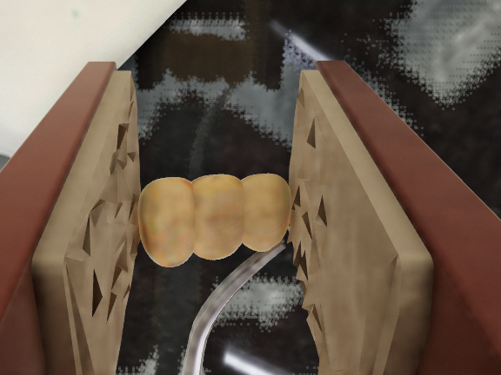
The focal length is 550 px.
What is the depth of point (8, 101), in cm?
8.9
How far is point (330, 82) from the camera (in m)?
0.060
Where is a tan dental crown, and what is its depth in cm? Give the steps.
Pixel: (202, 229)
Endpoints: (139, 224), (290, 214)
Span in the image = sqrt((290 - 139)^2 + (224 - 214)^2) = 151 px
Actual span ≈ 1.9 cm
Distance from the camera = focal length * actual span / span in the image = 550 * 1.9 / 151 = 6.9 cm
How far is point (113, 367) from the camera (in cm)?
5.1
